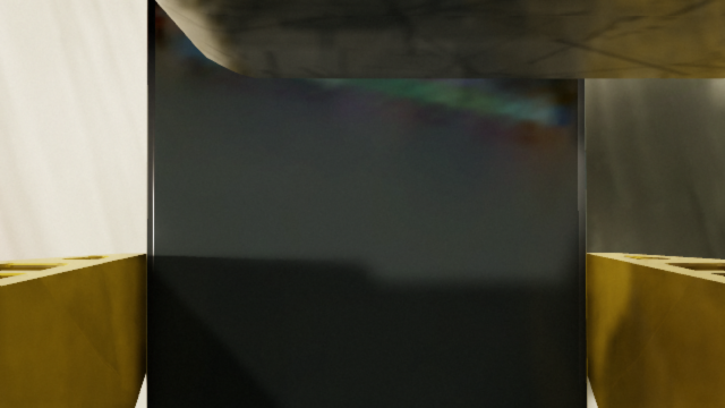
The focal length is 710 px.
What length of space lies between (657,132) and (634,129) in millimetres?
12

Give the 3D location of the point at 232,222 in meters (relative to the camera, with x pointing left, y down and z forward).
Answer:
(0.021, 0.003, 0.115)

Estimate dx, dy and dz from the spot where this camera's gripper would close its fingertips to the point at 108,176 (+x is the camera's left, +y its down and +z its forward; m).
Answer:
(0.137, -0.029, 0.256)

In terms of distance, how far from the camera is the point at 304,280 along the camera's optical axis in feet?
0.38

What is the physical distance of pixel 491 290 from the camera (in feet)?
0.38

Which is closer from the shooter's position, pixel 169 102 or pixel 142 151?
pixel 169 102

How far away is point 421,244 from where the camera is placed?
0.378ft

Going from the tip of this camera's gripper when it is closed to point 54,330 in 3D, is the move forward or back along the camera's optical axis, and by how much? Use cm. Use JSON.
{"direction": "back", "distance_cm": 3.8}

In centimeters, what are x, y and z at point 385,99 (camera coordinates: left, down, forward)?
(-0.4, -1.7, 11.6)

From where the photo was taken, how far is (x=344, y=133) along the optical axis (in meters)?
0.12

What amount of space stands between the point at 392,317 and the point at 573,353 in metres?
0.03

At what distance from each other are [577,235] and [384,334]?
0.04 meters

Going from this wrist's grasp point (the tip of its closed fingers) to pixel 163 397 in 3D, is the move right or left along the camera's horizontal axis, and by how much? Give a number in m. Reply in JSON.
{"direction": "left", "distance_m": 0.033}

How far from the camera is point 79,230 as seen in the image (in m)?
0.38

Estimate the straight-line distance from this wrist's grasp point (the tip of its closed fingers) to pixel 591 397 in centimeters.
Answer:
29.3

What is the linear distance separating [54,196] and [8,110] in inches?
2.05

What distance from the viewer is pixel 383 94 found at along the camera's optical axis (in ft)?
0.38

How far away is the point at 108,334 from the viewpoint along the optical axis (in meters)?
0.10

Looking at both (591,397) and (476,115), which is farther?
(591,397)

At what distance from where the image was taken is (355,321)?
0.378 feet

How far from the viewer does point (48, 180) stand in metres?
0.38

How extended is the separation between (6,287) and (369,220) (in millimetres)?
56

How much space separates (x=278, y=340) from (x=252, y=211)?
2.1 cm

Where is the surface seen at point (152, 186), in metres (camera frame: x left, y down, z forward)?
(0.034, -0.003, 0.116)
